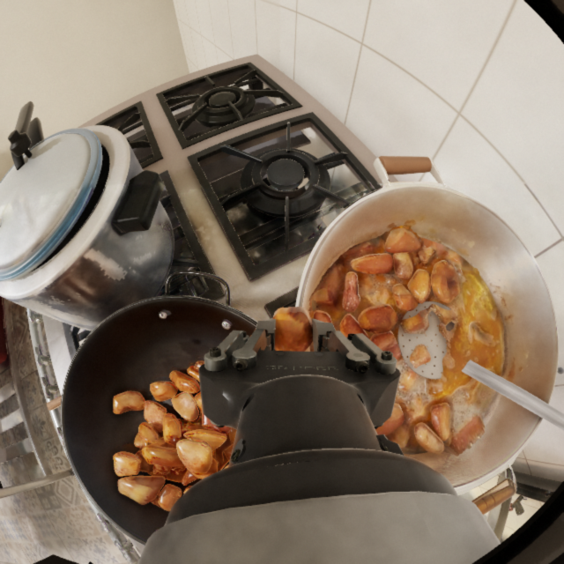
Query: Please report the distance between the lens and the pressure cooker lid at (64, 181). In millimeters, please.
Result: 220 mm
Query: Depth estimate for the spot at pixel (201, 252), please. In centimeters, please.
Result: 45.0 cm
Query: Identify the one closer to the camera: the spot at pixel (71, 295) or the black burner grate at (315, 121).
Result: The spot at pixel (71, 295)
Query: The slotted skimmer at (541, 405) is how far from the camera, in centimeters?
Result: 21.5 cm
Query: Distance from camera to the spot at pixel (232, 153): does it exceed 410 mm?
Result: Yes
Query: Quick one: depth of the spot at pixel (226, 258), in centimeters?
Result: 45.1 cm
